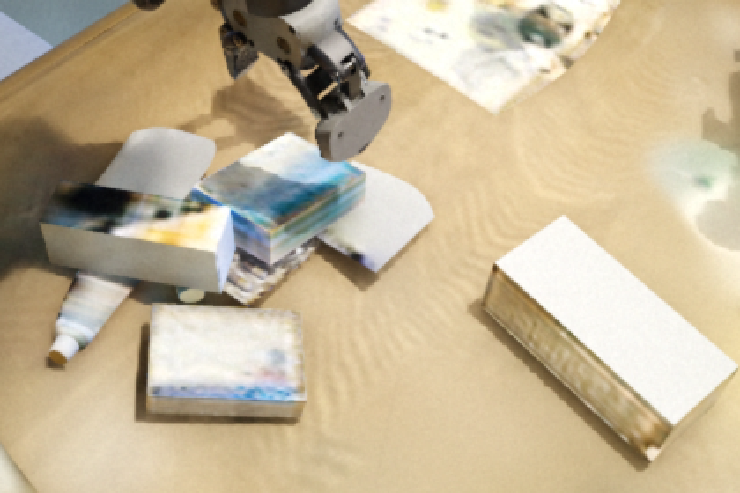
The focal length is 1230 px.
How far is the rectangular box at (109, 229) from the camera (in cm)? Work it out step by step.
True span ≈ 12.8 cm
Edges: (40, 218), (234, 251)
Apparent span = √((234 - 40)² + (251 - 218)²) = 197 px
Depth = focal length · true span / apparent span = 1230 · 12.8 / 197 = 79.9 cm
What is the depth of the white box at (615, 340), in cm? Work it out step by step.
True span ≈ 16.7 cm
Edges: (516, 248), (698, 418)
Apparent span = √((698 - 516)² + (418 - 248)²) = 249 px
Depth = focal length · true span / apparent span = 1230 · 16.7 / 249 = 82.5 cm
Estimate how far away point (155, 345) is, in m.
0.788
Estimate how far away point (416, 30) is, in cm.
105.7
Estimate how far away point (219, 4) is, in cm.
79.6
